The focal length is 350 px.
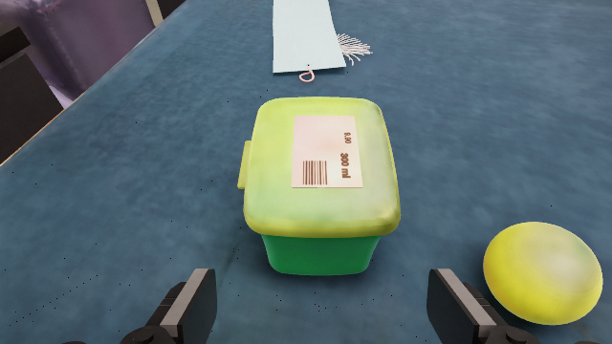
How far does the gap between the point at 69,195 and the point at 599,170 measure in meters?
0.38

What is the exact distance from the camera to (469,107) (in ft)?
0.99

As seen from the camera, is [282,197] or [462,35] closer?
[282,197]

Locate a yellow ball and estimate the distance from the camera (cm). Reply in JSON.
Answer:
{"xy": [540, 282], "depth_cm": 15.7}

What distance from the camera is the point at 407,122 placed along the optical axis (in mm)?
290

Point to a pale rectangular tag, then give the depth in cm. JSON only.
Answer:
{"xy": [301, 33], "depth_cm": 38.1}

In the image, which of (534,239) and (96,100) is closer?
(534,239)

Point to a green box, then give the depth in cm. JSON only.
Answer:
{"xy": [307, 220], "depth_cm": 14.9}

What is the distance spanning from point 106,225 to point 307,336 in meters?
0.15

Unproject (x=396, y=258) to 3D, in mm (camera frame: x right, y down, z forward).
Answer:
(55, 52, 211)

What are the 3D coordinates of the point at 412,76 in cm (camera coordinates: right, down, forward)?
(10.1, -9.0, 33.2)

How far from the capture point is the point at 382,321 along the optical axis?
18.8cm

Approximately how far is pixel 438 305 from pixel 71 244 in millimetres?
215

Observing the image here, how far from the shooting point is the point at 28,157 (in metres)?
0.27

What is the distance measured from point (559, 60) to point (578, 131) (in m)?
0.11

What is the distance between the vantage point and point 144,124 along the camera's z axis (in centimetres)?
29.0

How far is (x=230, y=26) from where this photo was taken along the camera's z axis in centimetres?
39.7

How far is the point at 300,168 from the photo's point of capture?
0.17 meters

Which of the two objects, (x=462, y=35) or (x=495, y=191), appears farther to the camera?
(x=462, y=35)

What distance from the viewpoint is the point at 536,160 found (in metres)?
0.26
